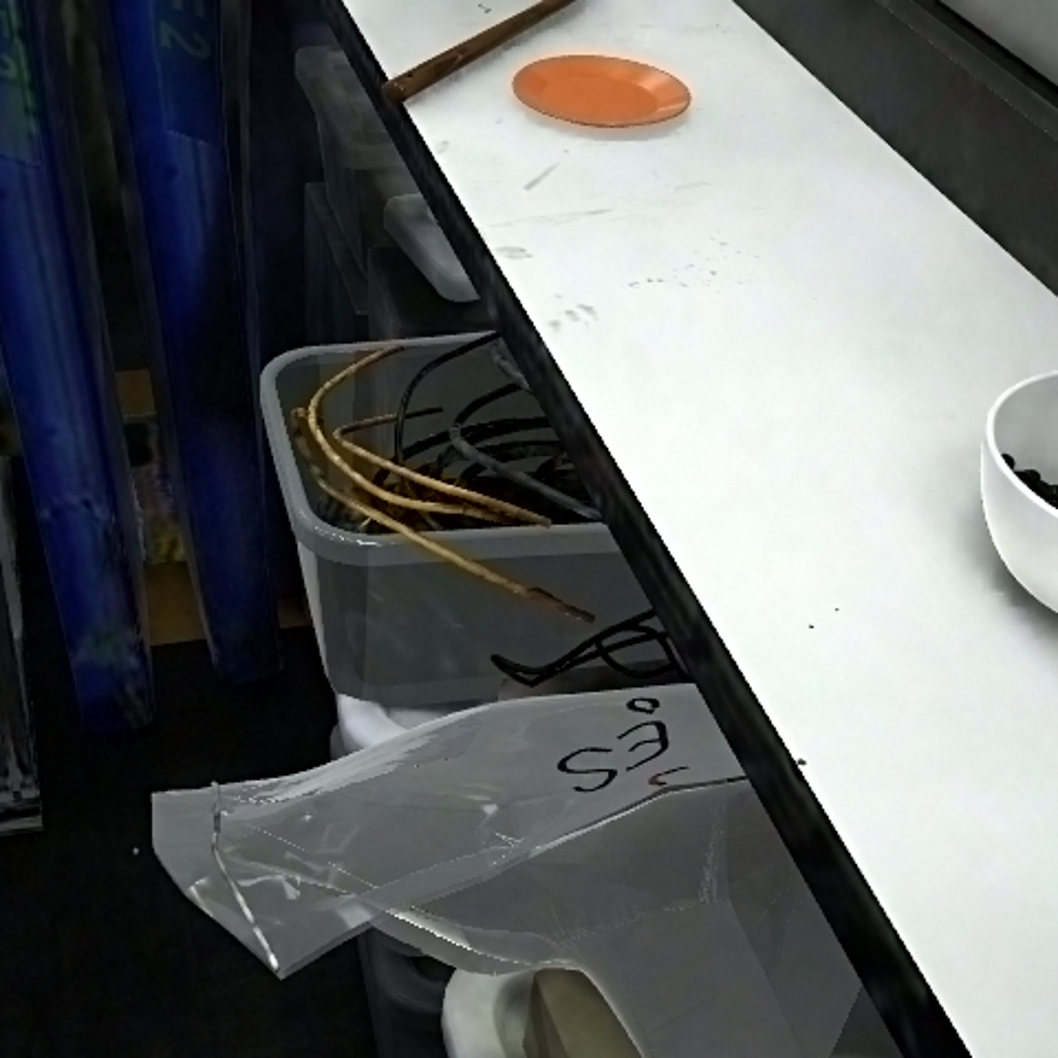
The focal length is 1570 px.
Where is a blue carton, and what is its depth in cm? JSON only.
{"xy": [29, 206], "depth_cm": 130.8}
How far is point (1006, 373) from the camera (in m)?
0.660
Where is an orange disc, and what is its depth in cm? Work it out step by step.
Position in the image: (642, 93)
Edge pixels: (514, 91), (689, 91)
Span in pixels = 689 - 514 = 175 px
Actual span ~ 9.9 cm
Distance from the camera = focal length * actual span / span in pixels = 1570 * 9.9 / 175 = 88.8 cm
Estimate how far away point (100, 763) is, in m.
1.663
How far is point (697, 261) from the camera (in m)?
0.731
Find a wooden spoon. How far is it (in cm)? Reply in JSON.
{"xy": [463, 54], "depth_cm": 90.4}
